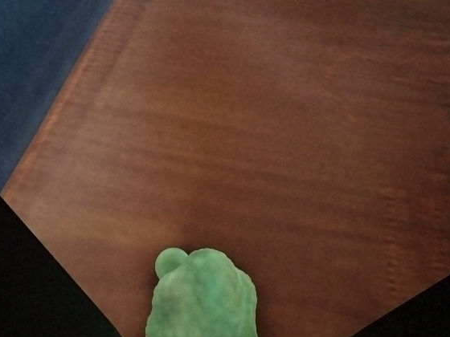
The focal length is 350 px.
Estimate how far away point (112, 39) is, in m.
0.191
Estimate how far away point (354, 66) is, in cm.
18.7
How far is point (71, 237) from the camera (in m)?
0.127
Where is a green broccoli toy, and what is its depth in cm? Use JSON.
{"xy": [192, 326], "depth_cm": 8.7}
